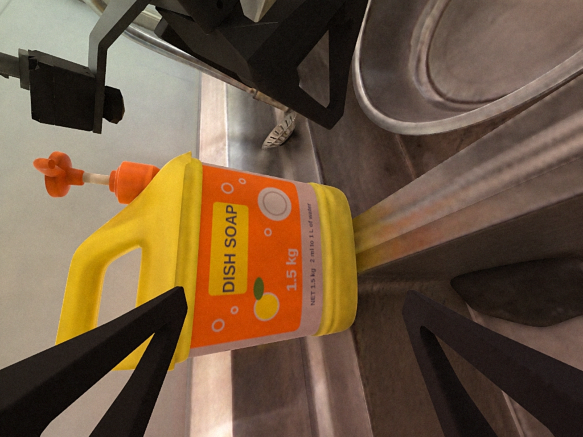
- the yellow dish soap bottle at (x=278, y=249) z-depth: 19.4 cm
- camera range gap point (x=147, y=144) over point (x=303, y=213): 16.0 cm
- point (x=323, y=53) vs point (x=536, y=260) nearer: Point (x=536, y=260)
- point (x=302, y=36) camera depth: 8.9 cm
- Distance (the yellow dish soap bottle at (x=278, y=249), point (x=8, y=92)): 42.8 cm
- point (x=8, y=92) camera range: 31.4 cm
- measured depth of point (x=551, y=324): 25.9 cm
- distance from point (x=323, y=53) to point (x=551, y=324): 53.9 cm
